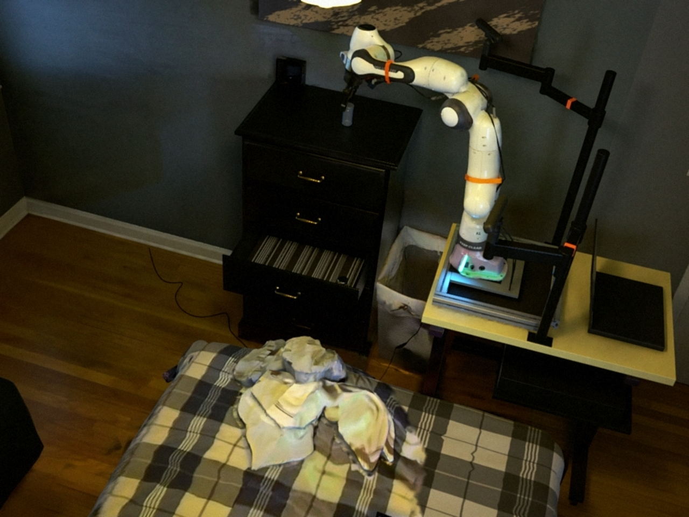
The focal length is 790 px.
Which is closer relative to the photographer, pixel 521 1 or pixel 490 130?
pixel 490 130

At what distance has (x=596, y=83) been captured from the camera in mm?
3132

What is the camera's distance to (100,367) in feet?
12.15

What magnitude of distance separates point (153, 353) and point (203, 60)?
55.48 inches

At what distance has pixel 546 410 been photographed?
3.02 meters

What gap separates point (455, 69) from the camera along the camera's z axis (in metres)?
2.65

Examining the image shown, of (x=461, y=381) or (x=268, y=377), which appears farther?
(x=461, y=381)

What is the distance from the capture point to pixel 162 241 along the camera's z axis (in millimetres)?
4383

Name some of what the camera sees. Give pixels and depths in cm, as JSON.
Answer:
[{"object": "clothes", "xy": [280, 384], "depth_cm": 279.5}, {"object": "furniture", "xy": [260, 154], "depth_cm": 320.8}, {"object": "open laptop computer", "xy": [637, 324], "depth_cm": 288.7}]

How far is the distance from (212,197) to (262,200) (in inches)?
32.33

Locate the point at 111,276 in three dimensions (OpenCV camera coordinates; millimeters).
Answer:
(-1242, 93, 4193)

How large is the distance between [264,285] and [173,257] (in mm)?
1229

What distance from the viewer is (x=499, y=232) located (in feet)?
7.50

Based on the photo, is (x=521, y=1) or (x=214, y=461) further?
(x=521, y=1)

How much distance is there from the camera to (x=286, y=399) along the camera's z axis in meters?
2.75

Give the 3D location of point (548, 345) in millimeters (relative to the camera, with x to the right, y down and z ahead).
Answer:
(724, 309, 2793)

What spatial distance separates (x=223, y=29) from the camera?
11.430 ft

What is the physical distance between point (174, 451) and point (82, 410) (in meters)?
1.05
